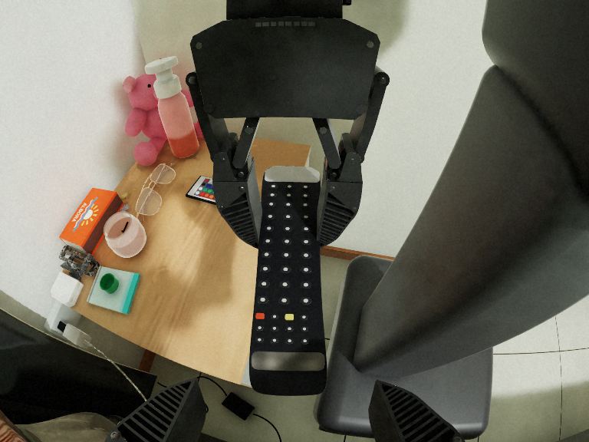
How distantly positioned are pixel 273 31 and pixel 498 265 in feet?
0.605

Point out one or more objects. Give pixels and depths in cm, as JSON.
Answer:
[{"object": "pink pump bottle", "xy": [182, 143], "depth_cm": 51.6}, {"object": "black power adapter", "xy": [235, 403], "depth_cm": 65.8}, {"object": "orange box", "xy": [83, 219], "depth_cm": 39.9}, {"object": "black marbled hair clip", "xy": [75, 268], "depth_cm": 35.0}, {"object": "small white case", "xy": [67, 295], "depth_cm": 32.8}, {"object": "black tv remote", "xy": [284, 331], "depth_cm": 15.5}]

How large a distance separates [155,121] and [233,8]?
52.5 centimetres

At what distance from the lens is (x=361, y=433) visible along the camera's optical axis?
451mm

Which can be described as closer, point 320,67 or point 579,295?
point 320,67

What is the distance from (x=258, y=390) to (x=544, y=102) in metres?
0.227

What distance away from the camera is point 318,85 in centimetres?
10.8

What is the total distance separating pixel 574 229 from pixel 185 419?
0.669ft

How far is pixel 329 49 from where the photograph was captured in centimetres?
9.7

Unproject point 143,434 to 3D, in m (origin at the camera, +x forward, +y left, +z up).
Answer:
(0.073, 0.060, -0.085)

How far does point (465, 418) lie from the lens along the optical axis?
42.7cm

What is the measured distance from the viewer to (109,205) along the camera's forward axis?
426 mm

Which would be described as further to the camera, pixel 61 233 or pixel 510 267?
pixel 61 233

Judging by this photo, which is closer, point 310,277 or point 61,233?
point 310,277

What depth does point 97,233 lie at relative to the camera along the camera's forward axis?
40.4cm

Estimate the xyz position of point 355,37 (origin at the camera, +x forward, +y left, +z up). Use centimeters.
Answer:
(9.2, -2.5, 7.5)

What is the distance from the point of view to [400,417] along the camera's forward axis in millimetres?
81

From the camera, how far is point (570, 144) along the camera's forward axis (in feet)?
0.251
